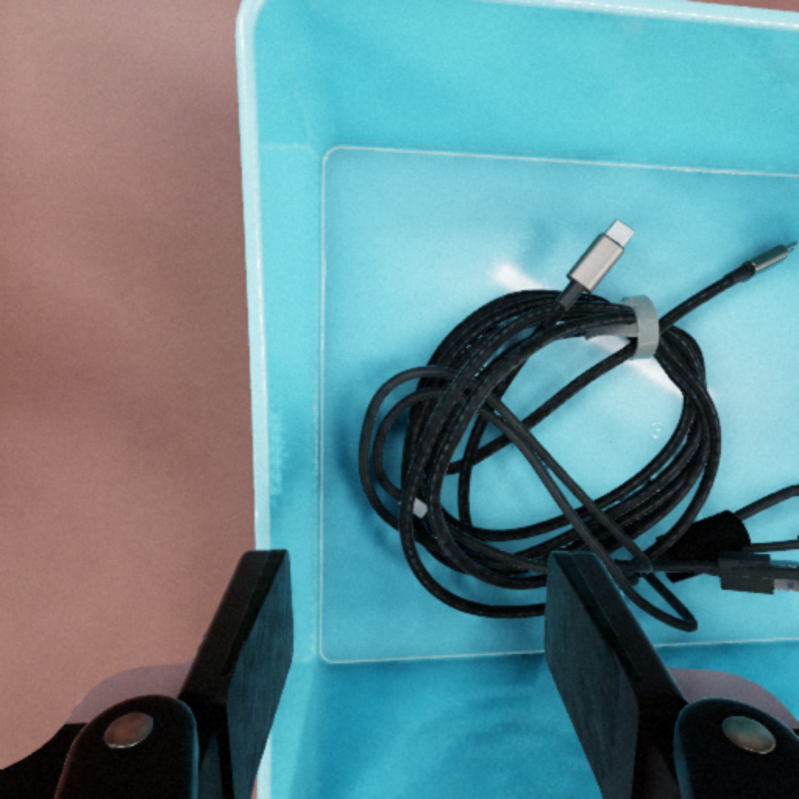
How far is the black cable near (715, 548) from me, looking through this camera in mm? 246
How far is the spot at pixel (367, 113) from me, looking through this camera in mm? 177
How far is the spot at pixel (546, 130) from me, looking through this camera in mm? 188
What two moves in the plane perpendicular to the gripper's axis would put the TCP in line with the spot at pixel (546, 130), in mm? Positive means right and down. [46, -105]
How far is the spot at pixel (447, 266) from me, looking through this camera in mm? 220
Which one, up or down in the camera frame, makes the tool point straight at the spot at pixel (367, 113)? up
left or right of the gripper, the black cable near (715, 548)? right
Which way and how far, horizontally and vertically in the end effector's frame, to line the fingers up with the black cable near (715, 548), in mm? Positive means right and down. [136, 61]
